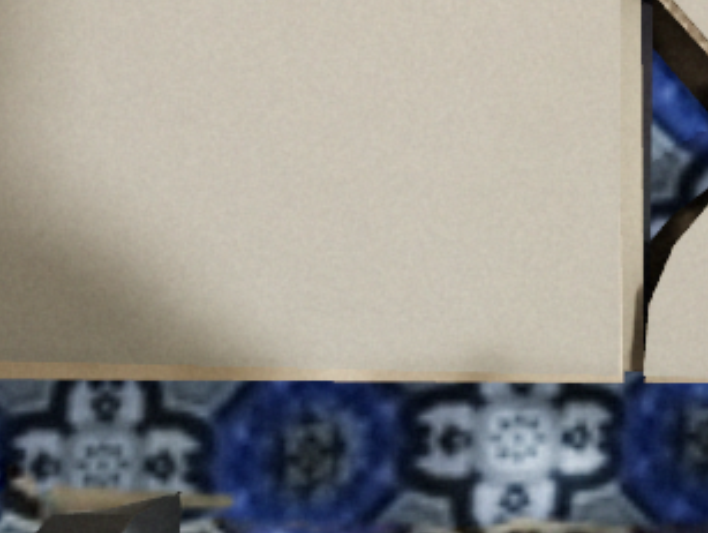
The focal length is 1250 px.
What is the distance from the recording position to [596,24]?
209mm

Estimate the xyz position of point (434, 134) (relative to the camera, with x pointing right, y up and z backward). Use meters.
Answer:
(0.014, 0.022, -0.209)

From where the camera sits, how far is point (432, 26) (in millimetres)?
211

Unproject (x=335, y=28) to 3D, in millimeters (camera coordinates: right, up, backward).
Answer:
(-3, 40, -212)

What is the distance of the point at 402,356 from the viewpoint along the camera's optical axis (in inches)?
8.14

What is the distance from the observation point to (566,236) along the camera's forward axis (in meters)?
0.207

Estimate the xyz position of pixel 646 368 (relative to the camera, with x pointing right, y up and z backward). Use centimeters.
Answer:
(4.8, -1.7, -20.4)

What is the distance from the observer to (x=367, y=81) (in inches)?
8.29

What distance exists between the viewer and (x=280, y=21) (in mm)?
212

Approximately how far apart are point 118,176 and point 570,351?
0.081m

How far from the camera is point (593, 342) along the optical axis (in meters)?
0.205

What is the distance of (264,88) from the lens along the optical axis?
0.694 feet

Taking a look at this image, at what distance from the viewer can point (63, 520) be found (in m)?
0.186
